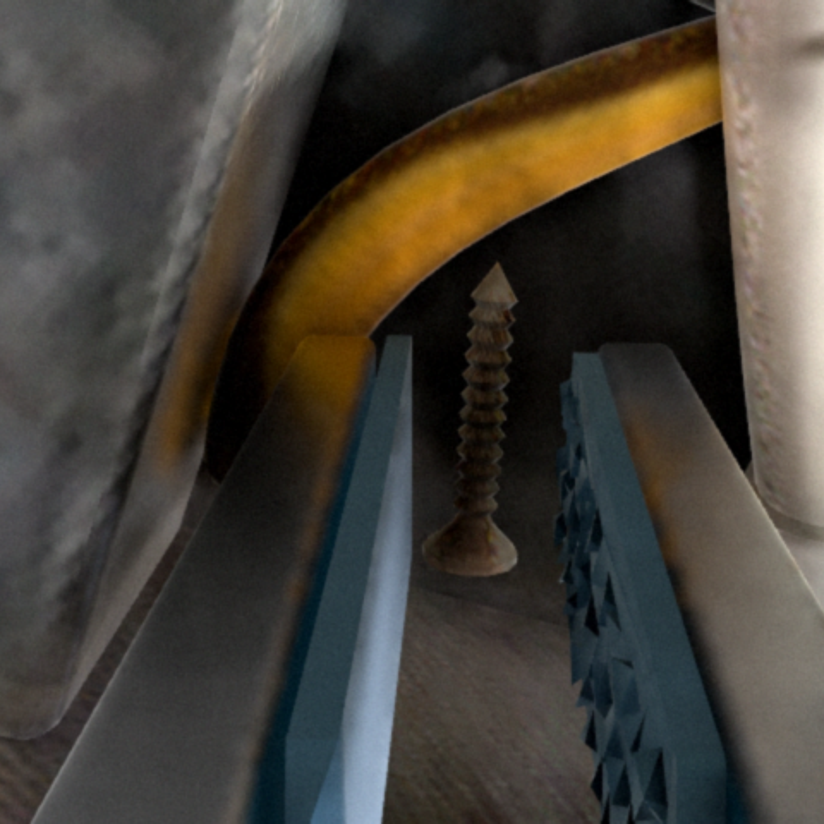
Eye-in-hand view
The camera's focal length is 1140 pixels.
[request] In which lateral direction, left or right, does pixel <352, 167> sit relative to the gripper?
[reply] left
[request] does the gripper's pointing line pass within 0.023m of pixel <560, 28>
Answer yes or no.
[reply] no
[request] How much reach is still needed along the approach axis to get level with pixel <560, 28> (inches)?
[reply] 0.6in
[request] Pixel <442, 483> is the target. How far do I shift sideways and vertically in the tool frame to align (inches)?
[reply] 0.2in to the left and 0.4in down
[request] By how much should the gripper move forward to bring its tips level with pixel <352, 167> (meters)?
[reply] 0.015m
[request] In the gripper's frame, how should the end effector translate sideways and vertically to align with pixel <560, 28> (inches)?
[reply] 0.3in to the right and 1.3in up
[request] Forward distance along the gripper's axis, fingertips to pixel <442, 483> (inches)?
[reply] 0.7in
